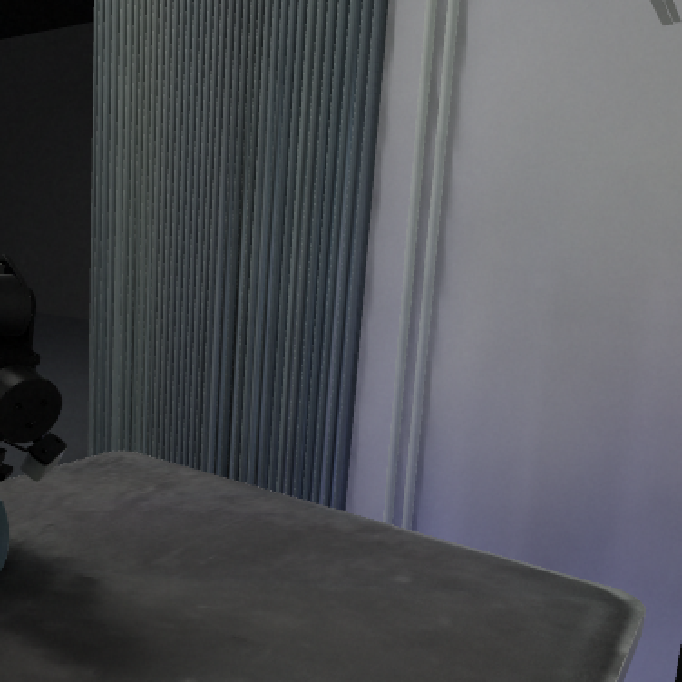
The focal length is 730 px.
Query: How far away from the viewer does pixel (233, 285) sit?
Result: Around 5.9 feet.
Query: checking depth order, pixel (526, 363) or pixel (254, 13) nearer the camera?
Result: Pixel (526, 363).
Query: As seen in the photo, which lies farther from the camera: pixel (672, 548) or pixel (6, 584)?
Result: Pixel (672, 548).
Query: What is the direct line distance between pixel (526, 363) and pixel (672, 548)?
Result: Around 1.4 feet.
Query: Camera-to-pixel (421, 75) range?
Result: Around 5.0 feet.
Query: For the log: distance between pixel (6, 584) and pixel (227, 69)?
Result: Around 4.6 feet.
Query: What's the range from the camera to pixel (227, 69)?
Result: Around 5.8 feet.
